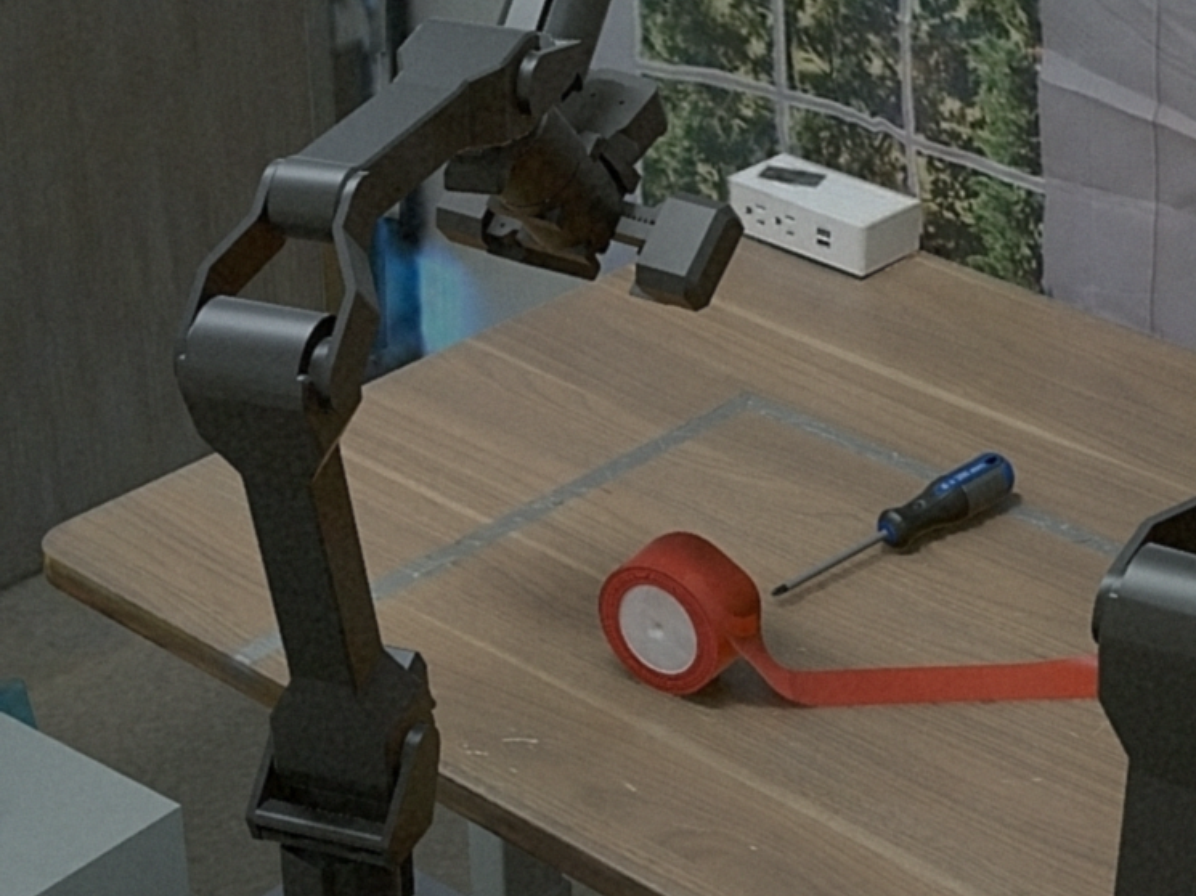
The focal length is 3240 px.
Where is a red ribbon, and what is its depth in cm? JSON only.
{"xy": [708, 619], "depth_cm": 192.5}
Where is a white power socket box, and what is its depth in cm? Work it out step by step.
Location: (817, 227)
Endpoints: (727, 183), (918, 249)
Apparent size = sqrt((918 - 727)^2 + (249 - 183)^2) = 202 px
True size: about 15.9 cm
Depth = focal length * true size / apparent size = 3240 * 15.9 / 202 = 255.0 cm
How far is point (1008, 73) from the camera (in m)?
2.40
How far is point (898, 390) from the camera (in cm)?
232.2
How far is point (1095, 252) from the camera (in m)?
2.42
